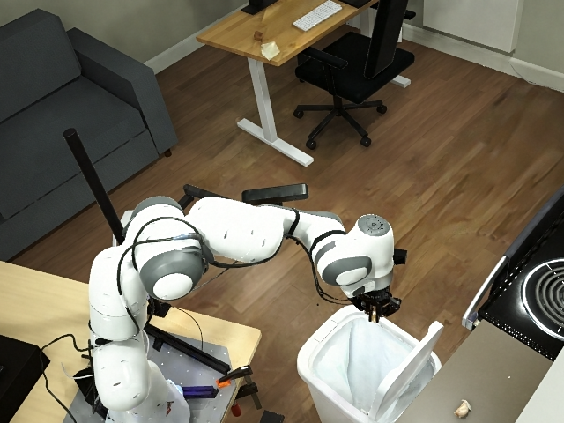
farther one between the oven handle seen at [466, 320] and the office chair seen at [355, 69]: The office chair.
depth of the keyboard seen at [305, 23]: 9 ft.
closer: the spot at [391, 40] or the spot at [330, 385]: The spot at [330, 385].
the office chair seen at [355, 69] to the spot at [80, 399] straight line: 7 ft.
depth reading for the spot at [261, 224]: 4 ft.
the spot at [353, 174] depth from viewpoint: 10 ft.
closest between the spot at [492, 315] and the spot at [333, 375]: The spot at [492, 315].
